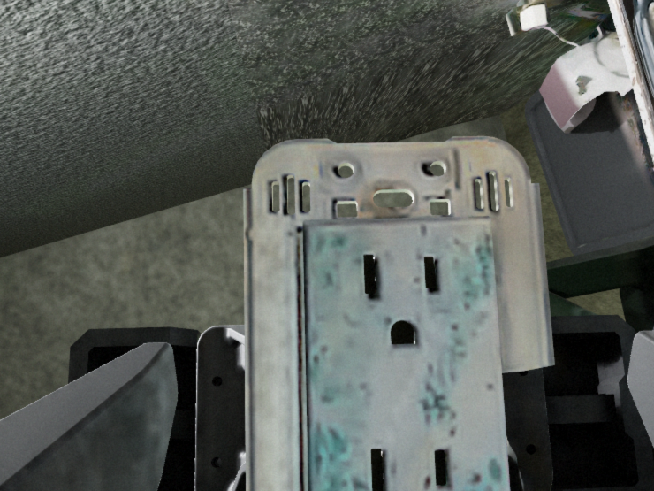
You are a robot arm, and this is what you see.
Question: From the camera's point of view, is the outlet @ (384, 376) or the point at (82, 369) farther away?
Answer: the point at (82, 369)

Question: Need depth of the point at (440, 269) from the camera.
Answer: 5.5 in

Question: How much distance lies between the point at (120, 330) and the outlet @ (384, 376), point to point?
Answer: 4.6 in

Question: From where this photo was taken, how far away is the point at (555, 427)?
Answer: 9.1 in

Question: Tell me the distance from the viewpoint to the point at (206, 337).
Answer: 8.3 in

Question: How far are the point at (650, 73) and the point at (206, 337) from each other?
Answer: 13.1 in

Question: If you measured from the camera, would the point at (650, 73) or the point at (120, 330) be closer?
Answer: the point at (120, 330)

